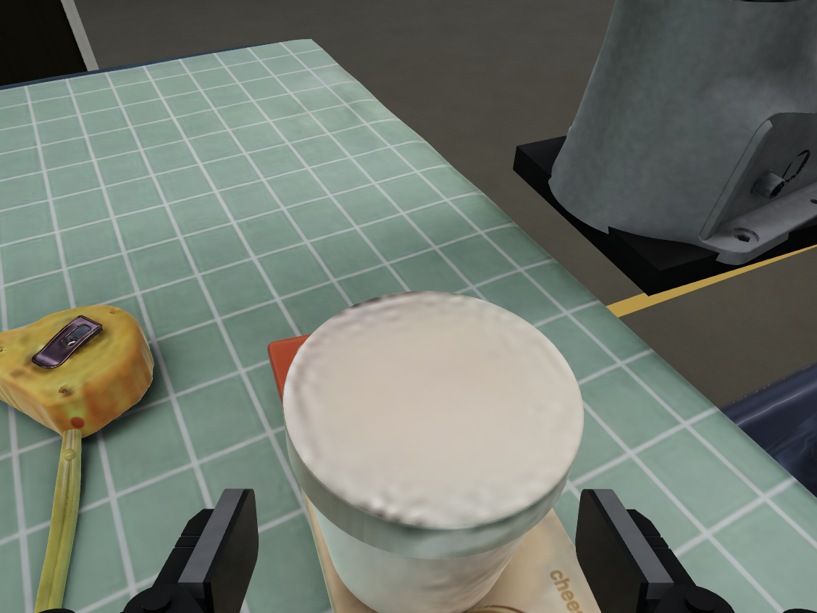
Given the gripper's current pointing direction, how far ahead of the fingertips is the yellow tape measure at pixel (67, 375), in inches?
4.7 in
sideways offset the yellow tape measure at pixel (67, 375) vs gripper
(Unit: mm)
161 mm left
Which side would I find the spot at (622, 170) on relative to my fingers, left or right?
right
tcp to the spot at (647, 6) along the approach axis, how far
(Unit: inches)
8.8 in
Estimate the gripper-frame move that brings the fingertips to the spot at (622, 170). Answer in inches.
5.5 in right, 3.2 in up and 9.8 in forward
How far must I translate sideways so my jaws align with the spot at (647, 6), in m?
0.134 m right
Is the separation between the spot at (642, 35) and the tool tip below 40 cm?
yes
